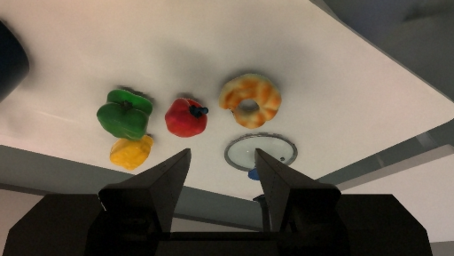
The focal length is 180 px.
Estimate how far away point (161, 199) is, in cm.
11.1
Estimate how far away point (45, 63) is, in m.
0.27
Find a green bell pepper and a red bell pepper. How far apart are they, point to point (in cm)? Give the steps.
Green bell pepper: at (132, 122), depth: about 26.5 cm
Red bell pepper: at (182, 114), depth: about 26.3 cm
Difference in the image plane: about 7.5 cm
Depth difference = 26.5 - 26.3 = 0.2 cm
Distance = sqrt(difference in the image plane^2 + depth difference^2) = sqrt(7.5^2 + 0.2^2) = 7.5 cm
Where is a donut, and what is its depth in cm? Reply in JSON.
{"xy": [251, 83], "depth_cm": 25.4}
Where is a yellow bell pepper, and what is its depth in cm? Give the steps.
Location: (135, 154)
Edges: (114, 143), (148, 157)
Apparent size = sqrt((148 - 114)^2 + (157 - 143)^2) = 37 px
Actual size: about 8.0 cm
Distance from the camera = focal length * actual size / apparent size = 180 * 8.0 / 37 = 38.9 cm
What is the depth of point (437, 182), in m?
0.50
